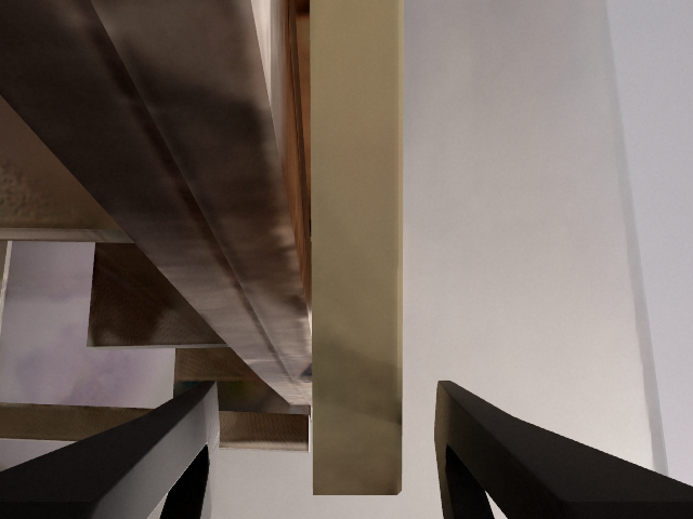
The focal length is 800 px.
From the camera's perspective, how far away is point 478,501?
14.7cm

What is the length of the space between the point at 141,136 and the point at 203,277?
11.4cm

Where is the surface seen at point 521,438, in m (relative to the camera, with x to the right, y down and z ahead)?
(0.025, 0.026, 0.116)

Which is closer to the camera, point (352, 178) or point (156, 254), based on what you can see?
point (352, 178)

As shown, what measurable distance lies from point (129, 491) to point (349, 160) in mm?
75

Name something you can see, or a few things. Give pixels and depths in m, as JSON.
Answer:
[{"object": "small wooden board", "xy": [347, 175], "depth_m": 0.150}]

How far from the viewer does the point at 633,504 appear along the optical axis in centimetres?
8.9

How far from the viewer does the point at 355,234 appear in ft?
0.497

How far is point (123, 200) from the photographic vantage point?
17.9cm

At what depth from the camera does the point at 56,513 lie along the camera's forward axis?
86mm

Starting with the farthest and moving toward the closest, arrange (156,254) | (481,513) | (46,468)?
1. (156,254)
2. (481,513)
3. (46,468)

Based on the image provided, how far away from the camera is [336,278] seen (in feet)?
0.499

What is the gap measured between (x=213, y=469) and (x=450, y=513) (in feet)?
0.154

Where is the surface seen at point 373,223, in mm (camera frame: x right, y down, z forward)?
(5, -7, 151)

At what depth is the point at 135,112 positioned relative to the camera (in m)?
0.134

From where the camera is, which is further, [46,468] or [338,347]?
[338,347]

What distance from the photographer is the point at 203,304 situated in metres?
0.297

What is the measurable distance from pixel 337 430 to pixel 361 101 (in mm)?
63
